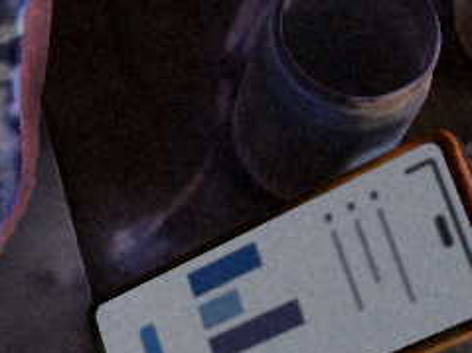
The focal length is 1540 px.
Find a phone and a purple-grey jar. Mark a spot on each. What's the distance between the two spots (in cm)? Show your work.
Phone: pixel (214, 336), depth ≈ 60.6 cm
Purple-grey jar: pixel (376, 48), depth ≈ 66.4 cm
Offset across the image ≈ 14.2 cm
Depth offset = 66.4 − 60.6 = 5.8 cm
Distance = √(offset across the image² + depth offset²) = √(14.2² + 5.8²) = 15.3 cm
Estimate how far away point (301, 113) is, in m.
0.603
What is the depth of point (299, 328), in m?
0.585
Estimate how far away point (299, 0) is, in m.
0.635
